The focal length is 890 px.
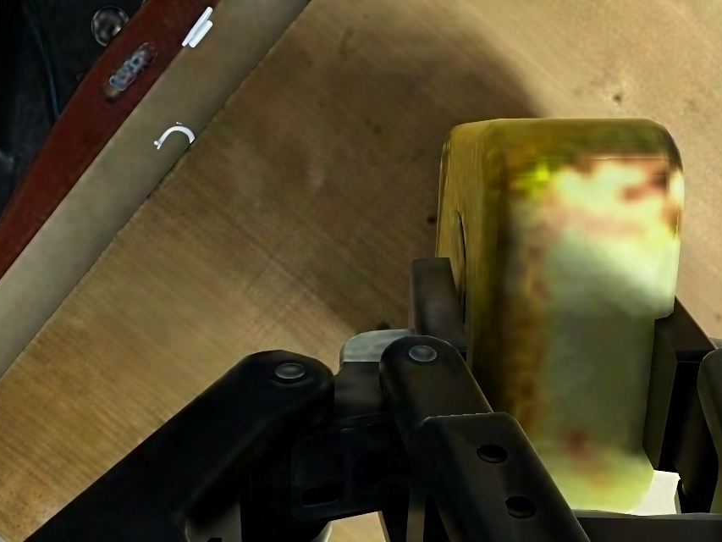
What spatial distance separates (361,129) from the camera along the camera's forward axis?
0.22 metres

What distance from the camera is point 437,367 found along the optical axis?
4.73 inches

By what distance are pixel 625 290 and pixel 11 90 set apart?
1.13 meters

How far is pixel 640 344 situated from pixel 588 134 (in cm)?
3.5

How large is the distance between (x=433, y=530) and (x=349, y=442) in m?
0.02

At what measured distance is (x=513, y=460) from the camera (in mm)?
94

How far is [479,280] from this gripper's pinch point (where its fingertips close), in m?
0.03

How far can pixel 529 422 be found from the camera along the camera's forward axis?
14.7cm

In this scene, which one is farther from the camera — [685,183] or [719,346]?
[685,183]

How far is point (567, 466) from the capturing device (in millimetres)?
148

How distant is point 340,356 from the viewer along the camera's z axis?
0.14 metres

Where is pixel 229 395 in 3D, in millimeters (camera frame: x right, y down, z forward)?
(-17, 16, 112)

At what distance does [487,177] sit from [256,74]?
9.6 cm

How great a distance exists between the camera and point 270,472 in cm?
12.1

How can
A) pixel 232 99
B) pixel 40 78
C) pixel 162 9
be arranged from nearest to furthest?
pixel 232 99 → pixel 162 9 → pixel 40 78

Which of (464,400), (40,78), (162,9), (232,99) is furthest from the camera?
(40,78)

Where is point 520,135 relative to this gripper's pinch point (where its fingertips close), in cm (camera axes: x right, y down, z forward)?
(-0.6, -2.8, -2.7)

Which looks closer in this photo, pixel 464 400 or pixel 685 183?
pixel 464 400

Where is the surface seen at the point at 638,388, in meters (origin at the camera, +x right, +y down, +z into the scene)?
(0.046, 0.019, 0.146)

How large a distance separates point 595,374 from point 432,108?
0.10m

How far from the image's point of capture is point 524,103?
0.22 metres

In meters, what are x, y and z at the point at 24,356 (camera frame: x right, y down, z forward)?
(-0.087, 0.022, 0.230)

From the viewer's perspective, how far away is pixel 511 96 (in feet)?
0.72

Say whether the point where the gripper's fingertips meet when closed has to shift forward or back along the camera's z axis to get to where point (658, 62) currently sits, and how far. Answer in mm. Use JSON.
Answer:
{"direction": "forward", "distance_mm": 48}

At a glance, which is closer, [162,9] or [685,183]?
[685,183]

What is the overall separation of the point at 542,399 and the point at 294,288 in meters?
0.10

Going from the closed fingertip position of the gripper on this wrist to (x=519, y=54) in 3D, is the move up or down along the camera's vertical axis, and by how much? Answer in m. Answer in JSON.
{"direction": "up", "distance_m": 0.060}
